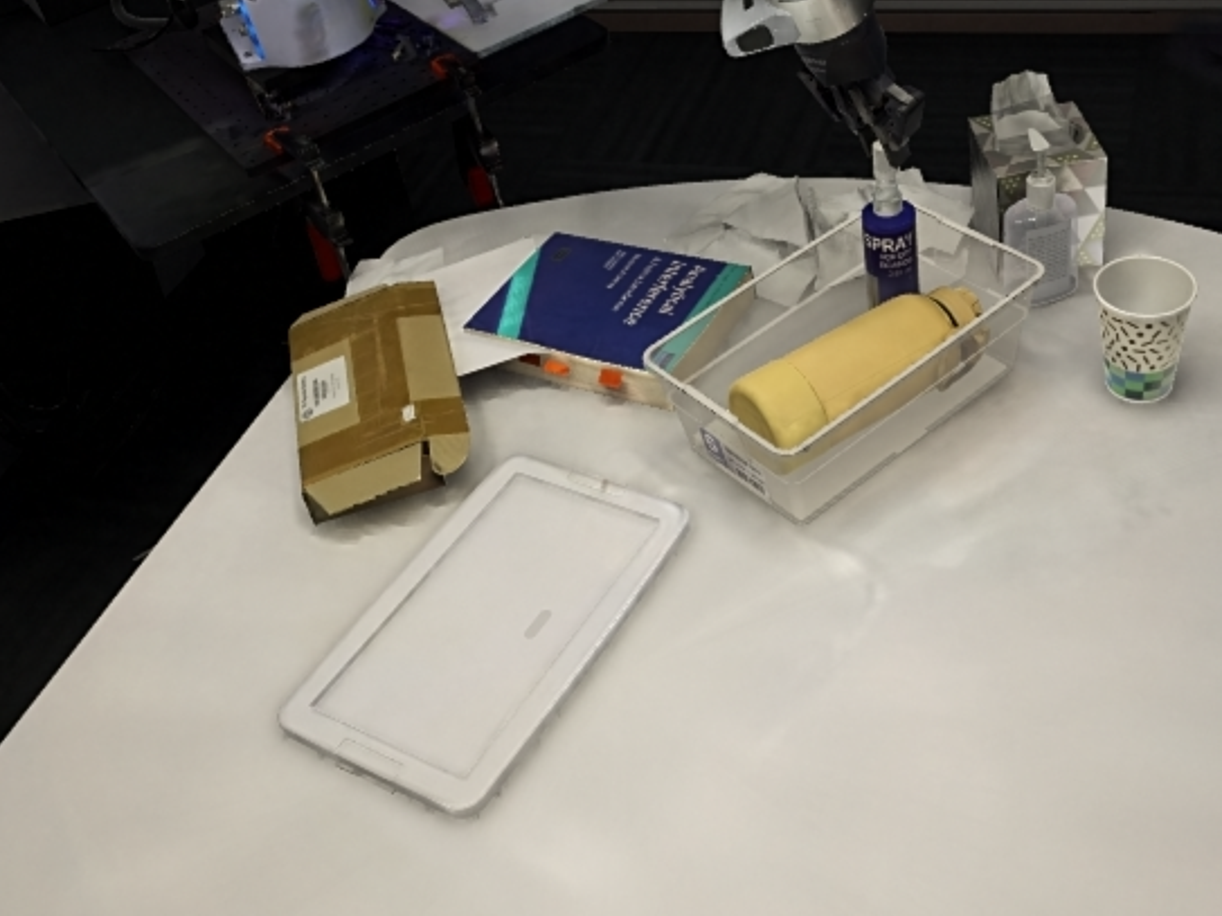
width check, the white patterned paper cup vs 0.14 ft: is it wider Answer: Yep.
Pick the nearer of the white tissue near (x=1009, y=113) and the white patterned paper cup. Answer: white patterned paper cup
Does the brown cardboard box near (x=383, y=365) measure less than 0.4 ft from side to side? Answer: Nope.
How long is the white patterned paper cup, measured along its longest visible side? Answer in feet. Answer: 0.4
The white plastic storage box lid length? Answer in feet. Answer: 1.1
